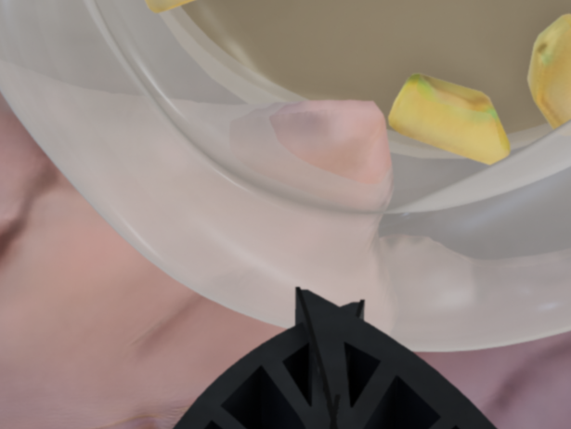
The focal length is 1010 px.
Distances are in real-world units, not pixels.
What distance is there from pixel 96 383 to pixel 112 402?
1.1 centimetres

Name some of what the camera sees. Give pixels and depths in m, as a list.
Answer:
- yellow food chunk (559, 51): 0.207 m

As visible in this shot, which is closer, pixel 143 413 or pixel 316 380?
pixel 316 380

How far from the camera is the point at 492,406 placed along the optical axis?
23.6 cm

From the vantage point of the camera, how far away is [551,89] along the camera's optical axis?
212 mm

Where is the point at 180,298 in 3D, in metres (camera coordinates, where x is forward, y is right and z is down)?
(0.215, -0.022, 0.018)

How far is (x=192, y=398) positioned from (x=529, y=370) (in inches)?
3.07

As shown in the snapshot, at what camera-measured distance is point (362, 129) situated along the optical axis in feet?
0.704

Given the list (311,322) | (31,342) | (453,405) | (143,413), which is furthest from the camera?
(143,413)

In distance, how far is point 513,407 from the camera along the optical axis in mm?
233

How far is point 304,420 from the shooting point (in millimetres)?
117

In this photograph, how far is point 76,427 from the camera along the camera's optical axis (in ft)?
0.775

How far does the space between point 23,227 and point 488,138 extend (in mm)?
101

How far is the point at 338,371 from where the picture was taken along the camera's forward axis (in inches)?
5.03

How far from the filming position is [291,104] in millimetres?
224

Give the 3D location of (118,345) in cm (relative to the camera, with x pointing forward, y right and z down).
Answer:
(21.1, -3.5, 2.7)

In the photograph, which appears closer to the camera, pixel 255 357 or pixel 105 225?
pixel 255 357

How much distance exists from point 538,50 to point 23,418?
0.138 metres
